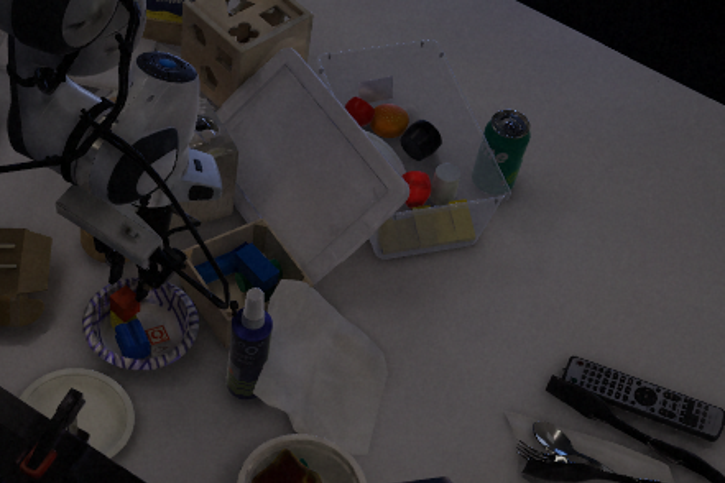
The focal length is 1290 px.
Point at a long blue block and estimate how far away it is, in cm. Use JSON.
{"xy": [262, 273], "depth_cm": 171.5}
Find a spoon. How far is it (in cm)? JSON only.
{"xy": [556, 439], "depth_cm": 164.5}
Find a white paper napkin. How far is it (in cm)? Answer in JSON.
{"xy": [347, 390], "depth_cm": 168.3}
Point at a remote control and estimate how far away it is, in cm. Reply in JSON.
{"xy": [674, 416], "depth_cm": 164.6}
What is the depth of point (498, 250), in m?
1.830
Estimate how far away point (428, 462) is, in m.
1.624
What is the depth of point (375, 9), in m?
2.124
